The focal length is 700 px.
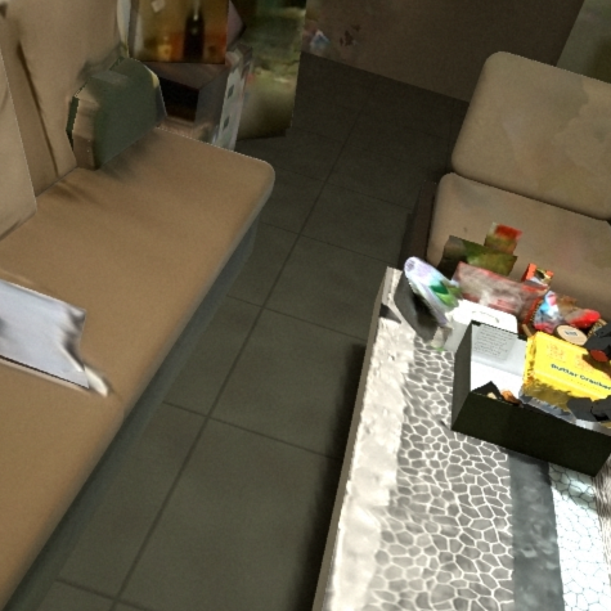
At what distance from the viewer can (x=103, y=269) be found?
1.712 meters

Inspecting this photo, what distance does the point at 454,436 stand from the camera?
153.0 cm

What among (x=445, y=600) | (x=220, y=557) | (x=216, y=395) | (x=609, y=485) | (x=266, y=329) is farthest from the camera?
(x=266, y=329)

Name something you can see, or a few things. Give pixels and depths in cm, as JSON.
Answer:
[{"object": "pastel pouch", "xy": [428, 314], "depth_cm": 177.2}, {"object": "paper", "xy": [32, 318], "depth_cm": 148.2}, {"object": "snack bag", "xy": [492, 292], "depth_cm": 179.4}]

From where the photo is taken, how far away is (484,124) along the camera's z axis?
265.4 centimetres

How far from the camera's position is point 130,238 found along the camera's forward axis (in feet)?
6.071

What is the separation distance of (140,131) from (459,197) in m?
1.173

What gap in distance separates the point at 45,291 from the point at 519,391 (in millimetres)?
1145

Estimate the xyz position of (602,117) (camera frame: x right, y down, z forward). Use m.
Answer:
(1.113, -0.703, 2.581)

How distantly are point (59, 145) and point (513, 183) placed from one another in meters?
1.682

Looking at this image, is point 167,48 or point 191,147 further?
point 167,48

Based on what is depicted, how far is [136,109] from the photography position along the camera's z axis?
87.40 inches

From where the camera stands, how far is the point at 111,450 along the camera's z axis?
5.303ft

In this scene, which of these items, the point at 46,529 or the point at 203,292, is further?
the point at 203,292

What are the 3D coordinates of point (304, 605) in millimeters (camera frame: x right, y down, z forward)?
(-3, 686, 1599)

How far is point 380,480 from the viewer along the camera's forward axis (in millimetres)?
1376

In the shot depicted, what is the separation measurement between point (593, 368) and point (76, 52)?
1.643 m

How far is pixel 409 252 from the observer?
248.1 cm
